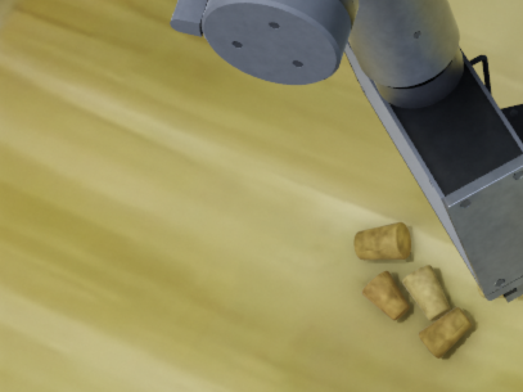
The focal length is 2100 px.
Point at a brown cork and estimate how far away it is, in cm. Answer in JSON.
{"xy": [441, 337], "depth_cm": 128.7}
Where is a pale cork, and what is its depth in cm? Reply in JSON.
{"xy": [418, 282], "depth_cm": 129.8}
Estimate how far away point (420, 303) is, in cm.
129.9
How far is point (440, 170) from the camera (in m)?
0.930
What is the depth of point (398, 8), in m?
0.894
